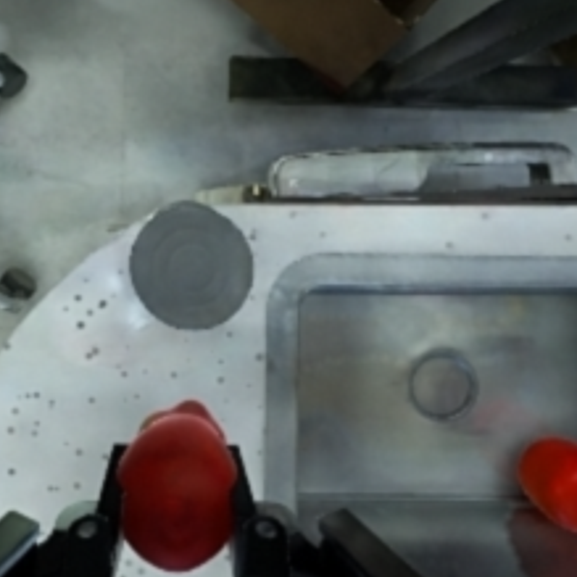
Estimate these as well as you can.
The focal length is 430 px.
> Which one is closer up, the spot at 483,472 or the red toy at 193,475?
the red toy at 193,475
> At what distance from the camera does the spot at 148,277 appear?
141 millimeters
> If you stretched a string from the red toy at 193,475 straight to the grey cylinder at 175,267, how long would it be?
61 millimeters
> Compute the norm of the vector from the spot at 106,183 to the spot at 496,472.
624 millimeters
